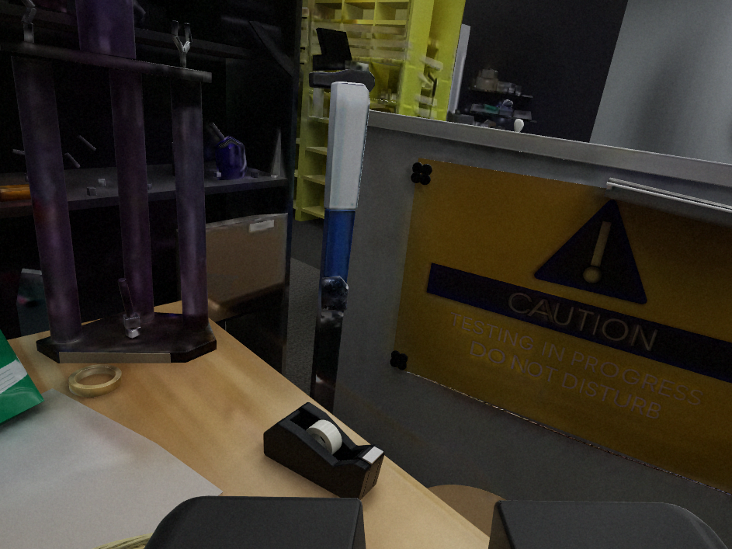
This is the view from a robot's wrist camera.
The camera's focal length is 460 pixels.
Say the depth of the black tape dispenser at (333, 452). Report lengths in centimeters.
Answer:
Around 54.6 cm.
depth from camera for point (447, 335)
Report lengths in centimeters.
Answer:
125.8 cm.
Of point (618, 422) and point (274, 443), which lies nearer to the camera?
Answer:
Point (274, 443) is nearer the lens.
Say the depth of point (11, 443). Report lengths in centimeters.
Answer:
Maybe 56.1 cm.
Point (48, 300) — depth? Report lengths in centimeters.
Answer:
Close to 70.1 cm.
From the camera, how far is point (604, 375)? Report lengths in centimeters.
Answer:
Roughly 107.5 cm from the viewpoint.
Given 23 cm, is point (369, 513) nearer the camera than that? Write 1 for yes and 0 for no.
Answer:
0
